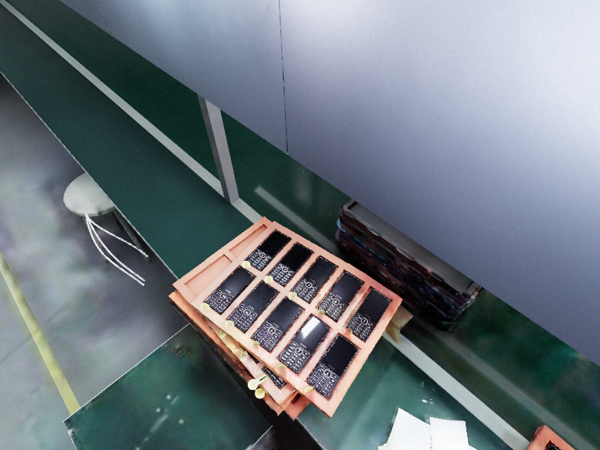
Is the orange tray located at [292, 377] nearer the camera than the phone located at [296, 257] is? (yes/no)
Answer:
yes
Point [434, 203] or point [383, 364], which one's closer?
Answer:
point [434, 203]
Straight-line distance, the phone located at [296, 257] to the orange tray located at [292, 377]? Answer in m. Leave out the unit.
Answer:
0.302
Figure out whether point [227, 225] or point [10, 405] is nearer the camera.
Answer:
point [227, 225]
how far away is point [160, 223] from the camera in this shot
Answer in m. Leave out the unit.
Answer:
1.177
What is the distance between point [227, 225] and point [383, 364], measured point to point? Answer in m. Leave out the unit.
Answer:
0.638
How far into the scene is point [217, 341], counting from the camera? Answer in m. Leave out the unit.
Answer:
0.844
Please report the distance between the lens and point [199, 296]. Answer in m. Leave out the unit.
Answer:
0.865
